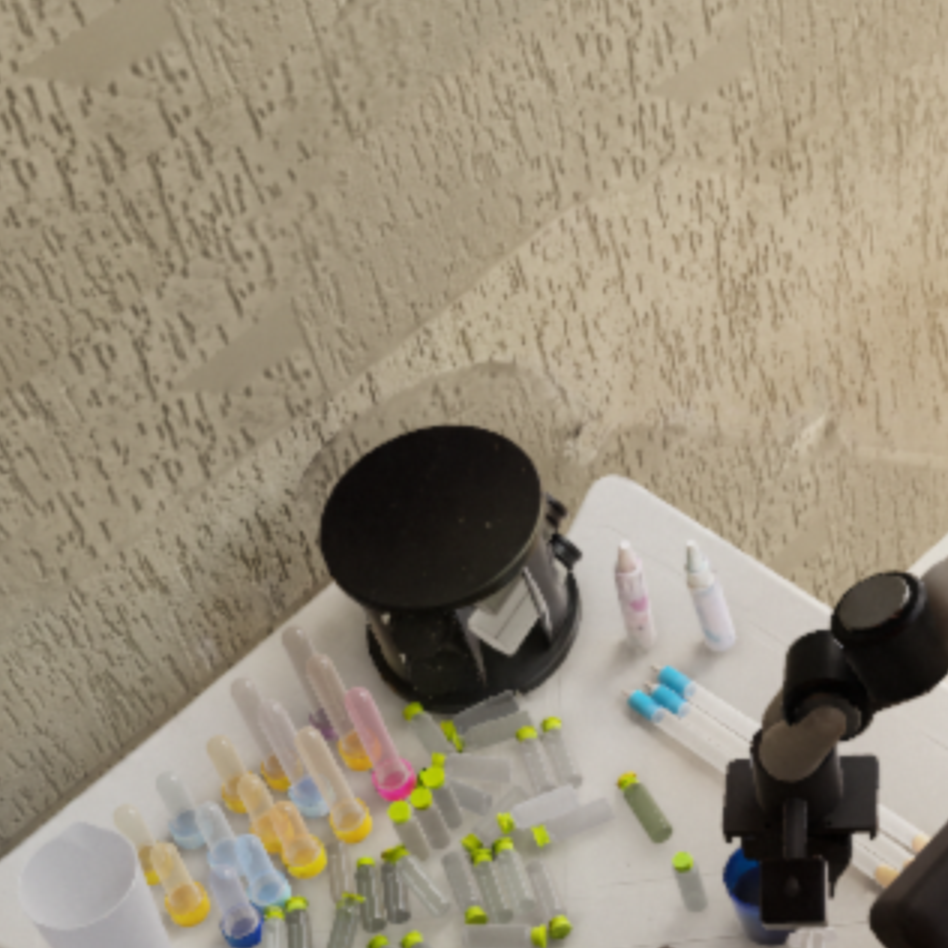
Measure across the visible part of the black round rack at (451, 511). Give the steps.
True size ~ 23.5 cm
Edges: (392, 438), (518, 698)
Size in pixels = sqrt((518 - 392)**2 + (698 - 438)**2) = 289 px
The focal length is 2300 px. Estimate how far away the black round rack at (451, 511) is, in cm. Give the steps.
Distance = focal length * true size / size in pixels = 2300 * 23.5 / 289 = 187.0 cm
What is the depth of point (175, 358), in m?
1.785
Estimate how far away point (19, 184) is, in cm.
160.9
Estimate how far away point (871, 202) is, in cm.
232.9
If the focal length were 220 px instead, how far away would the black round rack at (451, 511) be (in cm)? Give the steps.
Distance = focal length * true size / size in pixels = 220 * 23.5 / 289 = 17.9 cm
